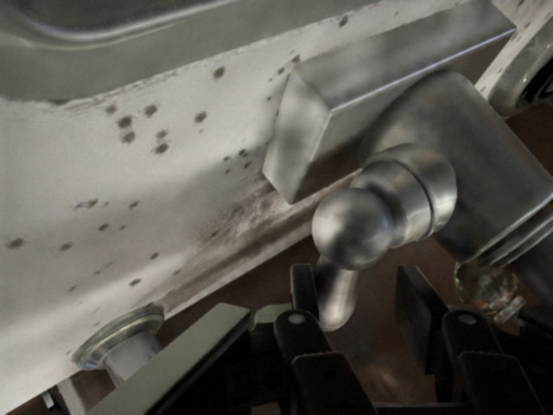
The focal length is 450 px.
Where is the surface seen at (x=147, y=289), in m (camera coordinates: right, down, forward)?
(-0.055, 0.034, 0.190)

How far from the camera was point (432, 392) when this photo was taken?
25.4cm

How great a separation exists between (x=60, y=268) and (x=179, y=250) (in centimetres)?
5.1

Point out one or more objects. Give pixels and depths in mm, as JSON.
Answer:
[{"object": "tap lever", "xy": [368, 222], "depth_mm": 123}]

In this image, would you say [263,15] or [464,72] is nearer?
[263,15]

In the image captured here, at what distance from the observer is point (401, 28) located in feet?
0.47

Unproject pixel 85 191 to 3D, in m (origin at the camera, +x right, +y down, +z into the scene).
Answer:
(-0.048, -0.004, 0.113)

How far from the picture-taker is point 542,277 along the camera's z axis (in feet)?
0.44

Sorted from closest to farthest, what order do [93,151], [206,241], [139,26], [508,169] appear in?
1. [139,26]
2. [93,151]
3. [508,169]
4. [206,241]

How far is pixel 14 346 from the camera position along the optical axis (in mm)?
157

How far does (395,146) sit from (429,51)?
0.03 metres

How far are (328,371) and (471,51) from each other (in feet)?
0.38

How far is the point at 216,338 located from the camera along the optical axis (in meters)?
0.10

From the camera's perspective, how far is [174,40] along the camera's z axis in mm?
87

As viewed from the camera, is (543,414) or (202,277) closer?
(543,414)

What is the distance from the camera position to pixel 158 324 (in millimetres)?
219

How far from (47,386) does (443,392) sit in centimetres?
17.9

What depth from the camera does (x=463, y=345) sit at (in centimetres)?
10.9
